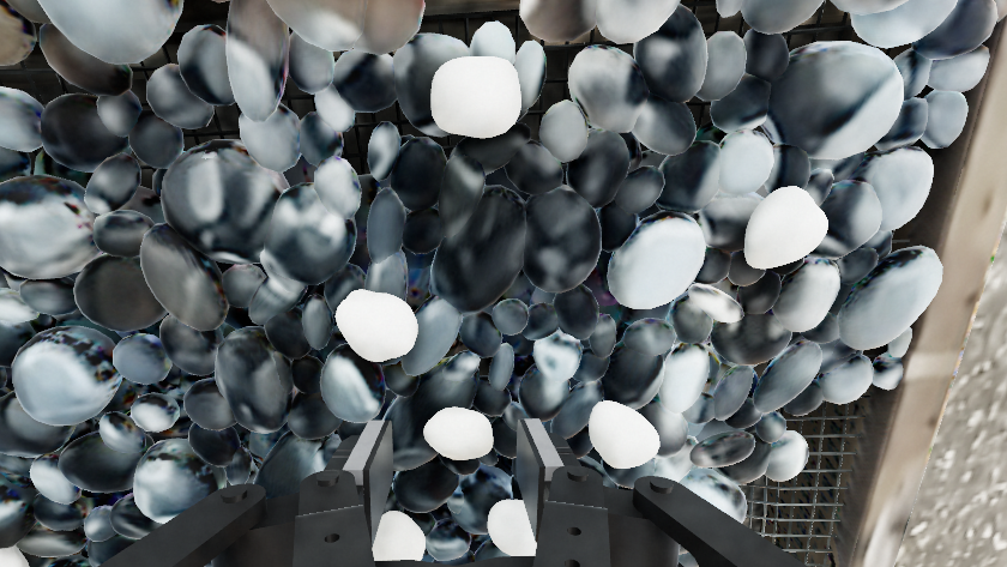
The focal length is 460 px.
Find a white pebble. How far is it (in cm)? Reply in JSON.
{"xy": [460, 429], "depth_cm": 14.6}
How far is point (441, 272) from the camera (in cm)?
14.6
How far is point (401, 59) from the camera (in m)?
0.12
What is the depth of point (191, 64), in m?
0.12
